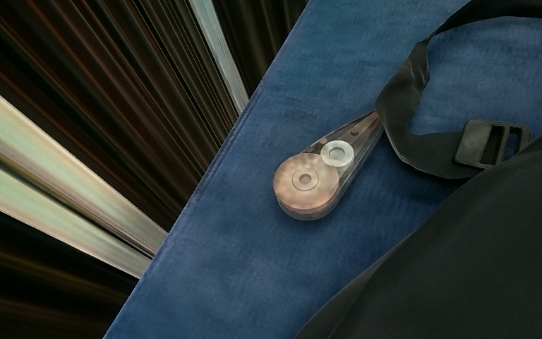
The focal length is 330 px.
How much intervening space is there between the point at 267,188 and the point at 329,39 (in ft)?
0.437

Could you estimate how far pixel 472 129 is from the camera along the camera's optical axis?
160 millimetres

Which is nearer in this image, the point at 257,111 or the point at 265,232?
the point at 265,232

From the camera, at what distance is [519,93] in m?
0.186

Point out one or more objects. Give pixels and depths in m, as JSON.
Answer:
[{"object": "correction tape dispenser", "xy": [340, 159], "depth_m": 0.168}]

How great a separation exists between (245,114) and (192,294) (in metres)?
0.118

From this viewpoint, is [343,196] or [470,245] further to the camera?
[343,196]

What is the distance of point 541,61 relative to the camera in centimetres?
19.5

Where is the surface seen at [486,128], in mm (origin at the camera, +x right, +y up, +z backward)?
(105, 20, -159)

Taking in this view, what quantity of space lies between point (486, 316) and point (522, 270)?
11mm

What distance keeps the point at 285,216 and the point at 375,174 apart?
54 mm

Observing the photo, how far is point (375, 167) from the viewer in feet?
0.589

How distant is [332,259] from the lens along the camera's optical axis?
0.516 ft

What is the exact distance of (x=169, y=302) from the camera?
0.162m

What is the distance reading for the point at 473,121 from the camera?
16.2 centimetres

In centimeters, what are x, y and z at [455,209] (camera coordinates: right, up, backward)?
(3.6, -0.8, -6.3)

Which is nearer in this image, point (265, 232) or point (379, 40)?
point (265, 232)

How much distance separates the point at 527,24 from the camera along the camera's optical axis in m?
0.213
